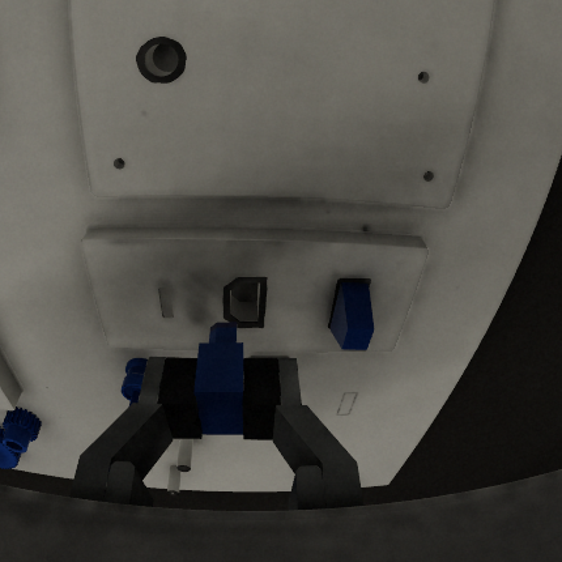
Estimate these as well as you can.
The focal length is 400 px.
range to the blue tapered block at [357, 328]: 12.5 cm
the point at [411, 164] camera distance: 11.0 cm
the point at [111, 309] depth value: 13.5 cm
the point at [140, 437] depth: 8.5 cm
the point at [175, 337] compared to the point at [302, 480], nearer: the point at [302, 480]
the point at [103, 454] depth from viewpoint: 7.7 cm
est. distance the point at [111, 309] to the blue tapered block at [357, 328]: 8.6 cm
